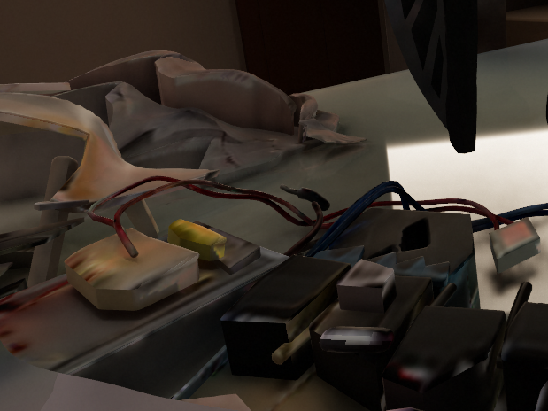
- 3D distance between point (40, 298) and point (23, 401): 0.065 m.
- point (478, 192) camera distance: 0.270 m.
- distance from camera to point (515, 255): 0.190 m.
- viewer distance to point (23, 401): 0.109 m.
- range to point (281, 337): 0.144 m.
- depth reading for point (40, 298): 0.171 m.
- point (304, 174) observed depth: 0.329 m.
